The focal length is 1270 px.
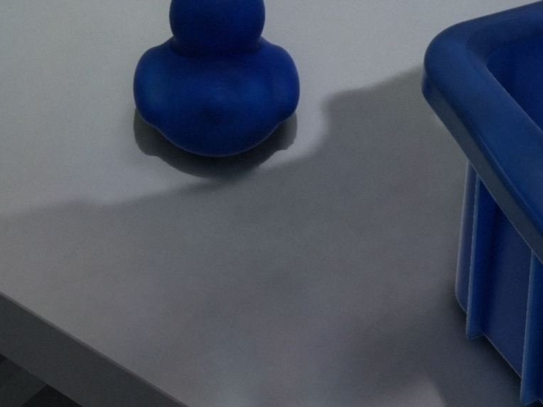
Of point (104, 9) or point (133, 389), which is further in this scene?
point (104, 9)

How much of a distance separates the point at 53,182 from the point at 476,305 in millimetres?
124

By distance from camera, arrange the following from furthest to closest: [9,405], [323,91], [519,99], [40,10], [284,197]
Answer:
[9,405] → [40,10] → [323,91] → [284,197] → [519,99]

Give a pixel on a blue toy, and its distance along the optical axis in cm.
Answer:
(201, 91), 34.4 cm

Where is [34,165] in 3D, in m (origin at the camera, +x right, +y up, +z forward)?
(-0.067, 0.011, 0.357)

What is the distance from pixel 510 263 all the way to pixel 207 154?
0.334ft

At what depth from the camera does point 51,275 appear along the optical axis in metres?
0.32

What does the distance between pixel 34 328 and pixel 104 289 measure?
0.02 m

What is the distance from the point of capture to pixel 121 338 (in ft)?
1.00

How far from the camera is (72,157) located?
1.179ft

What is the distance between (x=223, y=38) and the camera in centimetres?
34.7

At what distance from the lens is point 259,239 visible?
333 millimetres

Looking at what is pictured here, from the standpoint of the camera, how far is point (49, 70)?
39.3cm

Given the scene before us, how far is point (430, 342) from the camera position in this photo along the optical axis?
0.30m

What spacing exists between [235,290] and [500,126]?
0.09 m

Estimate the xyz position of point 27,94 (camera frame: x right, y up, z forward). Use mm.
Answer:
(-74, 33, 383)

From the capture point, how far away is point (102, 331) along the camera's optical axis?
1.008 ft

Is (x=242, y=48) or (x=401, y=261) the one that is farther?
(x=242, y=48)
